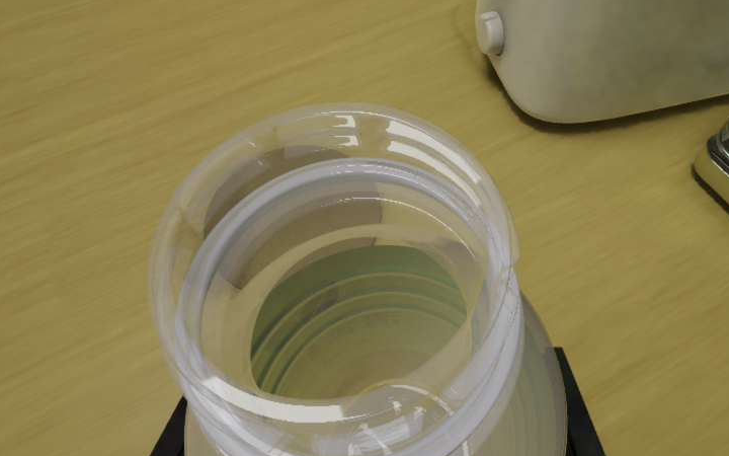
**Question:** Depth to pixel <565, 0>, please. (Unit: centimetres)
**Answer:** approx. 21.6 centimetres

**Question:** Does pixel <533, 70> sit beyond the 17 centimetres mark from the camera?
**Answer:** yes

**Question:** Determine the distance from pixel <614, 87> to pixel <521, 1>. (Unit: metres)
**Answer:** approx. 0.073 metres

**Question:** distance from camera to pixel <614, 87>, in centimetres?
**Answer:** approx. 25.7 centimetres

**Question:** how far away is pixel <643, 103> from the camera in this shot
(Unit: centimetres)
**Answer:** approx. 27.4 centimetres

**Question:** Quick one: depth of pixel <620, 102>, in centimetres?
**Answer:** approx. 26.9 centimetres

